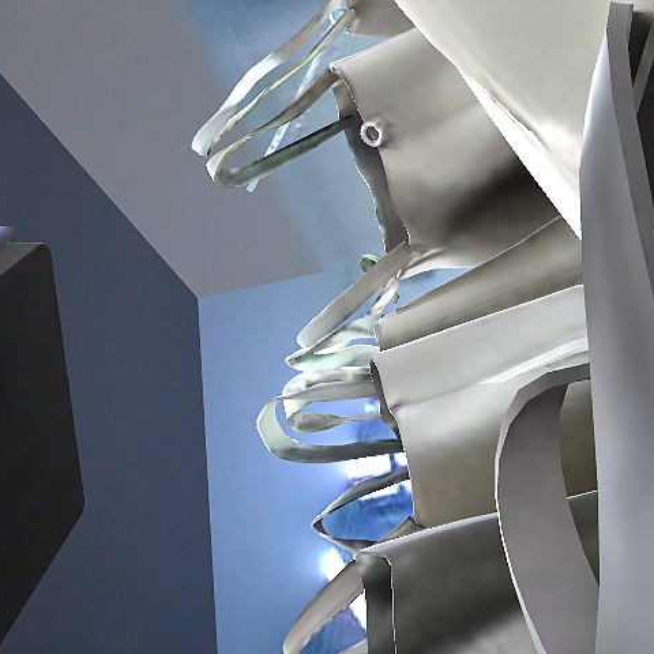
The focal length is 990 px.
How should the jaws travel relative to themselves to get to the point at (641, 551)?
[A] 27 millimeters right, 48 millimeters down, 48 millimeters forward
[B] 27 millimeters left, 48 millimeters up, 48 millimeters forward
[C] 27 millimeters right, 48 millimeters up, 48 millimeters forward
[D] 27 millimeters left, 48 millimeters down, 48 millimeters forward
Answer: A
